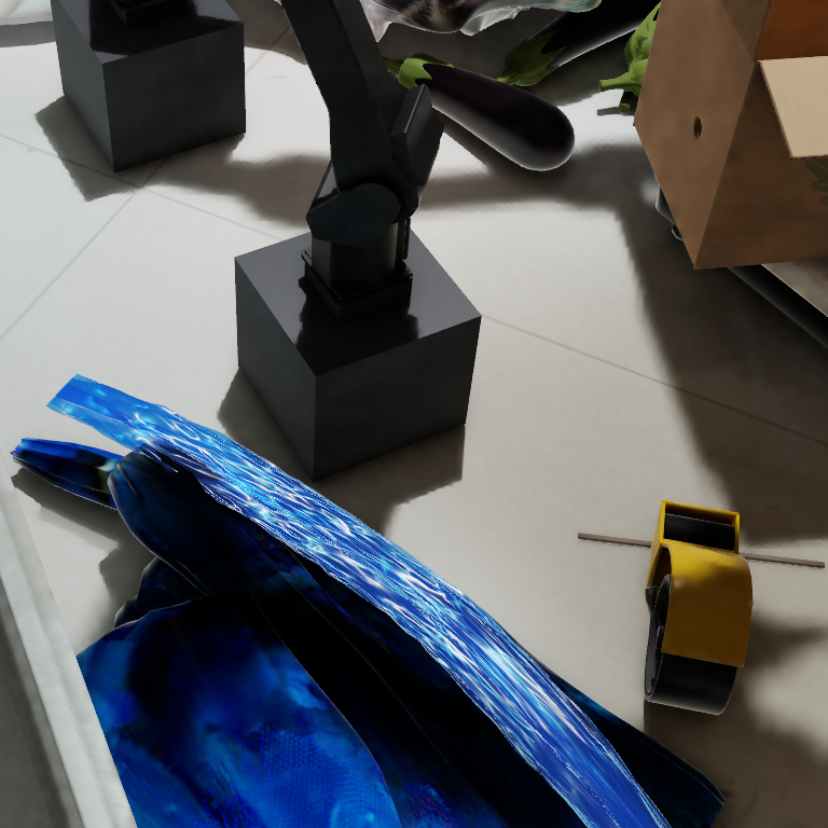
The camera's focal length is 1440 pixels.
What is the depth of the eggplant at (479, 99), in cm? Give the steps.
Real size: about 5.3 cm
Endpoints: (463, 125), (494, 79)
Size in the image = sqrt((494 - 463)^2 + (125 - 79)^2) = 55 px
Distance = focal length * real size / size in the image = 1440 * 5.3 / 55 = 138.8 cm
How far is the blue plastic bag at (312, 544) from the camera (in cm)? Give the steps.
Real size: about 49.2 cm
Endpoints: (109, 386), (665, 818)
Size in the image = sqrt((665 - 109)^2 + (818 - 386)^2) = 704 px
Distance = focal length * real size / size in the image = 1440 * 49.2 / 704 = 100.6 cm
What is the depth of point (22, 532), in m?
0.823
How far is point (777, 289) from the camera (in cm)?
121.9
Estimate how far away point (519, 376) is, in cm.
121.3
